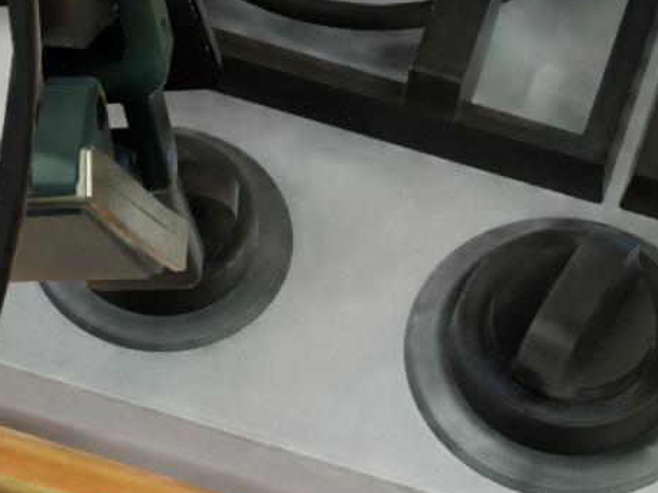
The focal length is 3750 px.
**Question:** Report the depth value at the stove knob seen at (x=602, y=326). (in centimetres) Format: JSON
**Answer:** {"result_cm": 68.6}

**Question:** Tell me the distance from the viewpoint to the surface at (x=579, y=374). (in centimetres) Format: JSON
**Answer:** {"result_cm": 68.2}

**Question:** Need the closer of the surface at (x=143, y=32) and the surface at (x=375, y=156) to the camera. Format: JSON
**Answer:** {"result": "surface at (x=143, y=32)"}

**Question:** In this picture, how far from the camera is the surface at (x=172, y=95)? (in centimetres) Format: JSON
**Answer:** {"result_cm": 72.7}

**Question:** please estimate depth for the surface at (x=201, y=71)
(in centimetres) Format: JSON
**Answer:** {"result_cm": 69.2}

